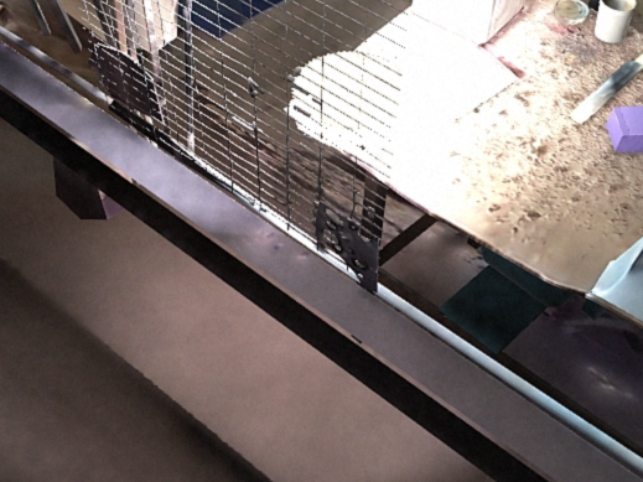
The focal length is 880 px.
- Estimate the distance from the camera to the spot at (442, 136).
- 2.14 m
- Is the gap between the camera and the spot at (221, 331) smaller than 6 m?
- Yes
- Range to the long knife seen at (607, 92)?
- 2.24 m
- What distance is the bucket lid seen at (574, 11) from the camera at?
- 2.44 m
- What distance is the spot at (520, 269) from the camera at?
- 2.40 m
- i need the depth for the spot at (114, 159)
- 1.79 m
